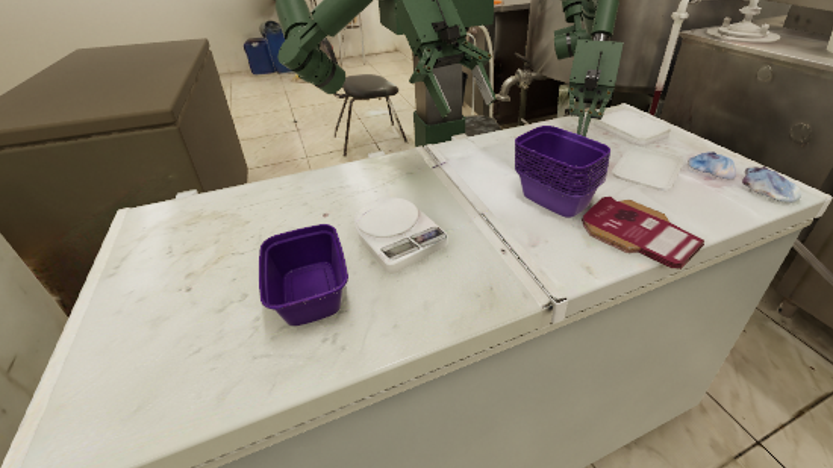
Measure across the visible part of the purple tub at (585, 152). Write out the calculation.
True size ≈ 15.8 cm
Opposite edges: (525, 133), (599, 161)
Size in pixels = √((599 − 525)² + (161 − 133)²) = 79 px
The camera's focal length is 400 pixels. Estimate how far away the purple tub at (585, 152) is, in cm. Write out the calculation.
Depth = focal length × true size / size in pixels = 400 × 15.8 / 79 = 80.0 cm
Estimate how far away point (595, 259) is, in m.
0.712
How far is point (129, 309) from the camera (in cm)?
64.1
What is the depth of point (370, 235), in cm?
73.5
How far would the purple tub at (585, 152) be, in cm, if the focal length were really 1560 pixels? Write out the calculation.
Depth = focal length × true size / size in pixels = 1560 × 15.8 / 79 = 312.0 cm
